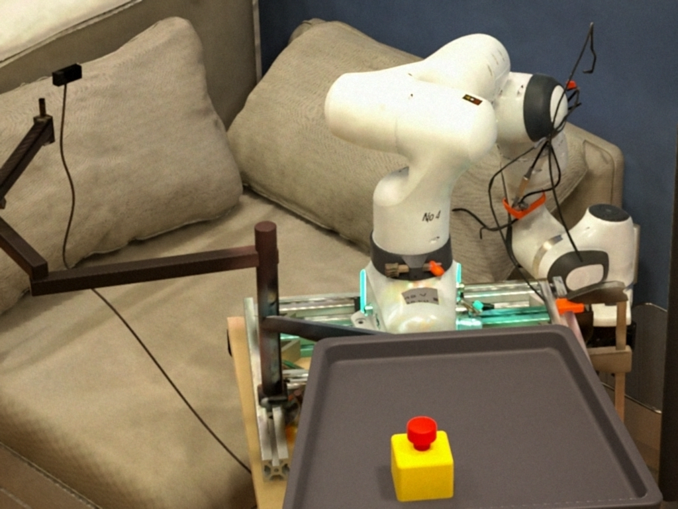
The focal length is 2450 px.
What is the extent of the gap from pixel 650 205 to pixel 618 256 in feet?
1.398

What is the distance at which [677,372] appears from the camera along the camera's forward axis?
3201 mm

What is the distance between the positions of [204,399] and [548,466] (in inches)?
42.29

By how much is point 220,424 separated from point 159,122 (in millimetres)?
648

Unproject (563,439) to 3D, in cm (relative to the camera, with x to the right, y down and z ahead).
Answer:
(28.8, 23.7, 313.9)

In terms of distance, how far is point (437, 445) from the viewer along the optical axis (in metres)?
3.039

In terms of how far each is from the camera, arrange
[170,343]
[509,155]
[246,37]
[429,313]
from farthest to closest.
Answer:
[246,37] → [170,343] → [509,155] → [429,313]

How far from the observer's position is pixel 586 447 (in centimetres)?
312.2

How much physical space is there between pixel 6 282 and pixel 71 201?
0.584 feet

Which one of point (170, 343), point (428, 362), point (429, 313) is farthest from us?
point (170, 343)

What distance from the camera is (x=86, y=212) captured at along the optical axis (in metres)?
4.248

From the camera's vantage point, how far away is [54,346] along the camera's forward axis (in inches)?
165.30

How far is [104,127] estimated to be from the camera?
428.2 cm

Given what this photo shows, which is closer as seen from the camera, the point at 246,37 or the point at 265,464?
the point at 265,464

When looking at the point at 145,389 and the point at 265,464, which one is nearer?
the point at 265,464

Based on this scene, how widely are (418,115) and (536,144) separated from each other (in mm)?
329

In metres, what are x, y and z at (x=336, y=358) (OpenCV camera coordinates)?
(-0.004, 0.140, 3.297)

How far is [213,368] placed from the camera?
162.16 inches

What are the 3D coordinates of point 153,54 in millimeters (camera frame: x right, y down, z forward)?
(-333, -359, 4392)

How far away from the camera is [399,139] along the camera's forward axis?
3.439m

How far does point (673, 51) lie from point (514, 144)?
54.5 cm

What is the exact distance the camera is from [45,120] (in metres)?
3.562

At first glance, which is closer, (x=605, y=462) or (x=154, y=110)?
(x=605, y=462)
